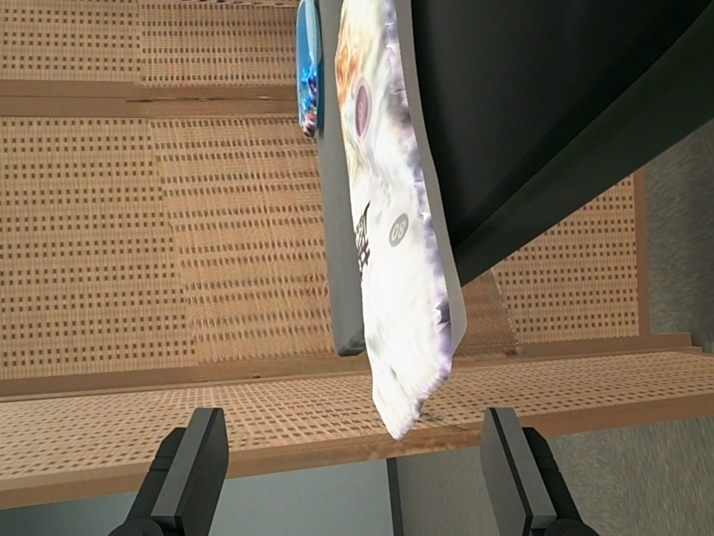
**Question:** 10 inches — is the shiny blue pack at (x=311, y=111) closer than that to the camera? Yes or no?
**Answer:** No.

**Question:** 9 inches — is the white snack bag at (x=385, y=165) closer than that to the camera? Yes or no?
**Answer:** Yes.

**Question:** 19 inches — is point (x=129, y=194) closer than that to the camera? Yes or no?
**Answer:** No.

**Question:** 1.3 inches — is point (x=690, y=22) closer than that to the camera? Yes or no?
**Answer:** No.

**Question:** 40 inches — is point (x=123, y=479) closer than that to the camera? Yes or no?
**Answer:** Yes.

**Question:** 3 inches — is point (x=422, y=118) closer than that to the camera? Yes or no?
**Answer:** No.

